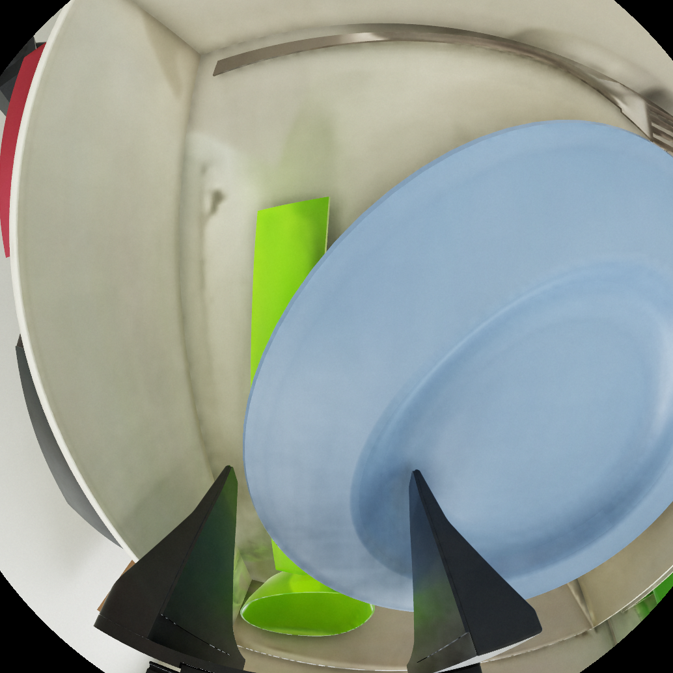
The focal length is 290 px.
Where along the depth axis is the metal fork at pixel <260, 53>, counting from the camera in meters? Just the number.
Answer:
0.074
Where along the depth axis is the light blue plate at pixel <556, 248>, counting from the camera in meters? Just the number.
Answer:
0.058
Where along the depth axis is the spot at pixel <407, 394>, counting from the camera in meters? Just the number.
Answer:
0.082
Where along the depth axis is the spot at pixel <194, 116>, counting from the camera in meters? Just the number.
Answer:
0.089
